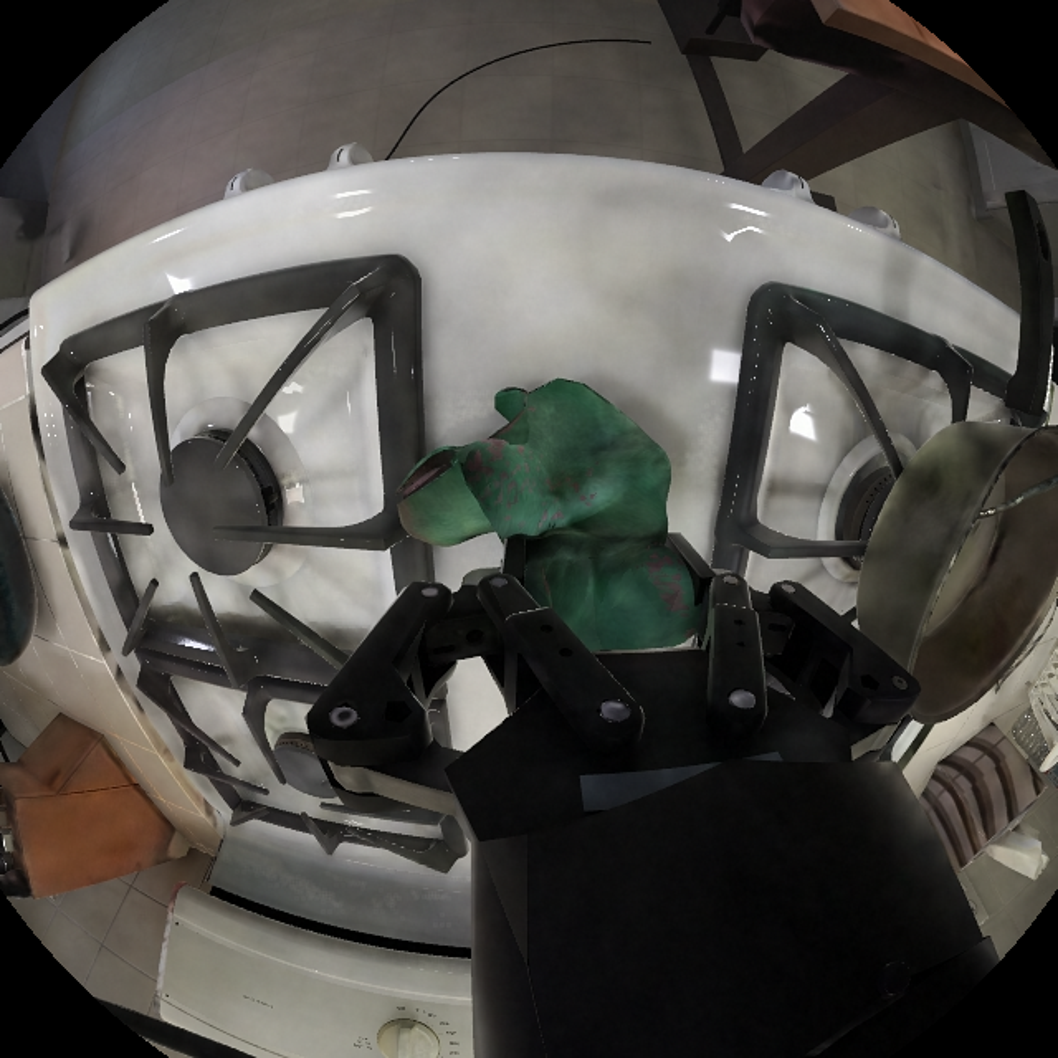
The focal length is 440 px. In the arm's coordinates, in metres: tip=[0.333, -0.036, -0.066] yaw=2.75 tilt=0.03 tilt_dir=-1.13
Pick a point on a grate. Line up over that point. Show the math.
Grate: at (265, 685)
Going straight down, the gripper lands at: (583, 519)
Error right in the picture ≈ -0.192 m
Error up in the picture ≈ -0.118 m
Picture right, in the arm's axes = (cos(yaw), sin(yaw)) = (cos(2.75), sin(2.75)) = (-0.924, 0.382)
Picture up, in the arm's axes = (-sin(yaw), cos(yaw)) = (-0.382, -0.924)
Move = error right × picture right + error up × picture up = -0.192 × (-0.924, 0.382) + (-0.118) × (-0.382, -0.924) = (0.222, 0.036) m
Target = tip + move = (0.333, -0.036) + (0.222, 0.036) = (0.555, 0.000) m
Distance to move = √(0.222² + 0.036²) = 0.225 m
Already lined up (within 0.02 m)? 0.225 ≥ 0.02, so no
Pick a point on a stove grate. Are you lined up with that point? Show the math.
Stove grate: at (852, 319)
Going straight down, the gripper lands at: (583, 519)
Error right in the picture ≈ 0.122 m
Error up in the picture ≈ 0.110 m
Picture right, in the arm's axes = (cos(yaw), sin(yaw)) = (cos(2.75), sin(2.75)) = (-0.924, 0.382)
Picture up, in the arm's axes = (-sin(yaw), cos(yaw)) = (-0.382, -0.924)
Move = error right × picture right + error up × picture up = 0.122 × (-0.924, 0.382) + 0.110 × (-0.382, -0.924) = (-0.155, -0.055) m
Target = tip + move = (0.333, -0.036) + (-0.155, -0.055) = (0.178, -0.091) m
Distance to move = √((-0.155)² + (-0.055)²) = 0.164 m
Lined up (within 0.02 m)? 0.164 ≥ 0.02, so no
